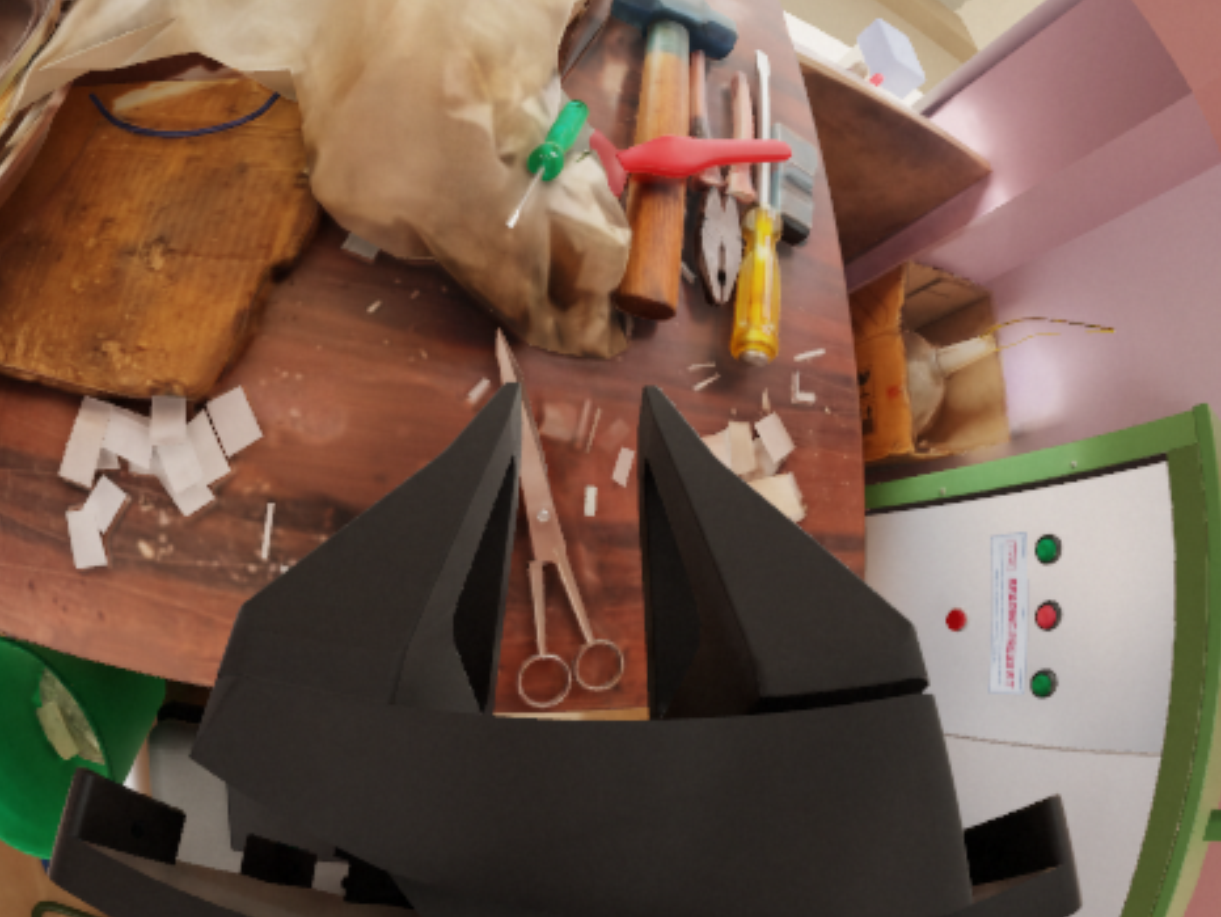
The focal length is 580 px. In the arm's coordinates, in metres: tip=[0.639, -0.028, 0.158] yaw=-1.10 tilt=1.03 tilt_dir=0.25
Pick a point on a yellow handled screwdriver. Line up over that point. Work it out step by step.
Yellow handled screwdriver: at (761, 323)
Where the gripper would land: (461, 481)
Error right in the picture ≈ 0.153 m
Error up in the picture ≈ 0.094 m
Picture right, in the arm's axes = (cos(yaw), sin(yaw)) = (cos(-1.10), sin(-1.10)) = (0.454, -0.891)
Picture up, in the arm's axes = (-sin(yaw), cos(yaw)) = (0.891, 0.454)
Move = error right * picture right + error up * picture up = 0.153 * (0.454, -0.891) + 0.094 * (0.891, 0.454) = (0.153, -0.094) m
Target = tip + move = (0.639, -0.028) + (0.153, -0.094) = (0.792, -0.122) m
Length of the move = sqrt(0.153^2 + (-0.094)^2) = 0.180 m
Lined up to begin with (within 0.02 m)? 0.180 >= 0.02, so no
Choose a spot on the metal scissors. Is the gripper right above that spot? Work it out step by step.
Metal scissors: at (548, 527)
Where the gripper would land: (461, 481)
Error right in the picture ≈ 0.041 m
Error up in the picture ≈ -0.019 m
Picture right, in the arm's axes = (cos(yaw), sin(yaw)) = (cos(-1.10), sin(-1.10)) = (0.454, -0.891)
Picture up, in the arm's axes = (-sin(yaw), cos(yaw)) = (0.891, 0.454)
Move = error right * picture right + error up * picture up = 0.041 * (0.454, -0.891) + (-0.019) * (0.891, 0.454) = (0.002, -0.045) m
Target = tip + move = (0.639, -0.028) + (0.002, -0.045) = (0.641, -0.073) m
Length of the move = sqrt(0.002^2 + (-0.045)^2) = 0.045 m
Lined up (within 0.02 m)? 0.045 >= 0.02, so no
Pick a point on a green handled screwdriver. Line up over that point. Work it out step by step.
Green handled screwdriver: at (548, 155)
Where the gripper would land: (461, 481)
Error right in the picture ≈ 0.014 m
Error up in the picture ≈ 0.131 m
Picture right, in the arm's axes = (cos(yaw), sin(yaw)) = (cos(-1.10), sin(-1.10)) = (0.454, -0.891)
Picture up, in the arm's axes = (-sin(yaw), cos(yaw)) = (0.891, 0.454)
Move = error right * picture right + error up * picture up = 0.014 * (0.454, -0.891) + 0.131 * (0.891, 0.454) = (0.123, 0.047) m
Target = tip + move = (0.639, -0.028) + (0.123, 0.047) = (0.762, 0.019) m
Length of the move = sqrt(0.123^2 + 0.047^2) = 0.132 m
Lined up to begin with (within 0.02 m)? 0.132 >= 0.02, so no
